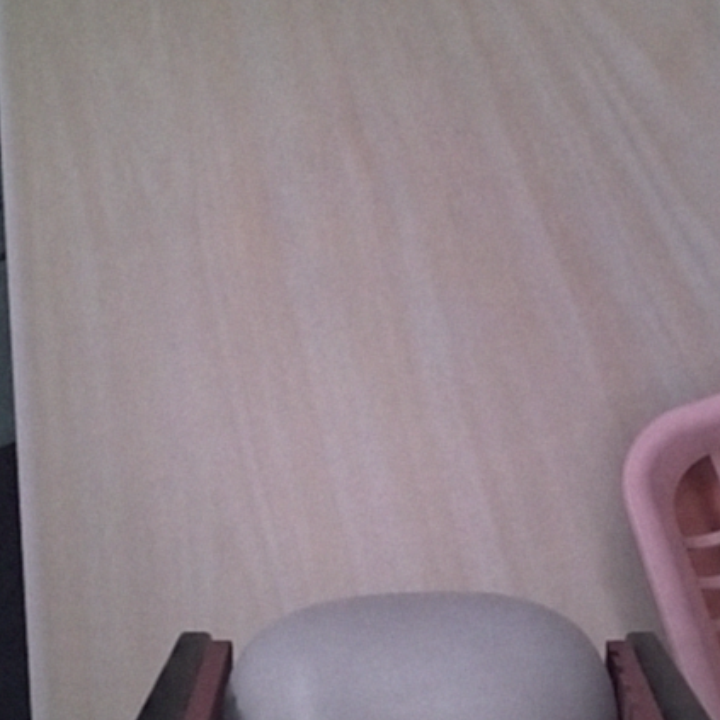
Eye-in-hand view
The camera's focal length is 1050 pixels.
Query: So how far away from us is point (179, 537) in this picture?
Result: The camera's distance to point (179, 537) comes out to 309 mm.
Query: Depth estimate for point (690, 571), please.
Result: Along the camera's viewing axis, point (690, 571) is 225 mm out.
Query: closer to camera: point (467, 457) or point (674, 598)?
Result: Out of point (467, 457) and point (674, 598), closest to the camera is point (674, 598).
